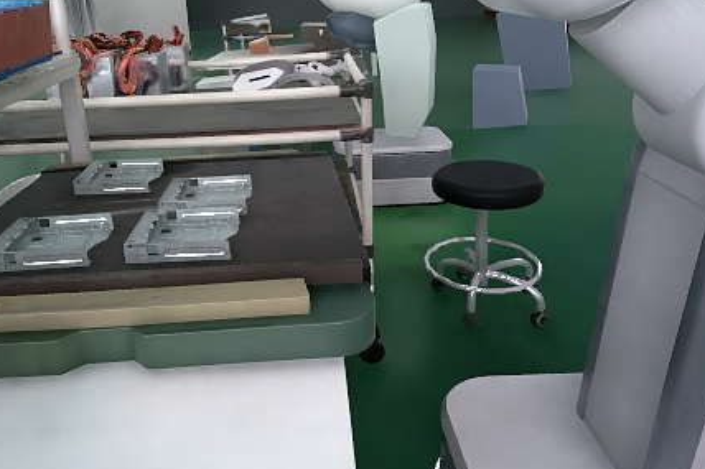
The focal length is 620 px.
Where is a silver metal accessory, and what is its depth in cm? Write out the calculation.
Pixel: (127, 171)
Edge pixels: (76, 177), (161, 175)
Span in pixels = √((161 − 76)² + (177 − 175)²) = 85 px
Actual span ≈ 13.9 cm
Distance from the camera = focal length × actual span / span in pixels = 620 × 13.9 / 85 = 101.4 cm
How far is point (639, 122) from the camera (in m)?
0.81
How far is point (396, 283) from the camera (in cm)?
226.1
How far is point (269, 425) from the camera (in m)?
0.50
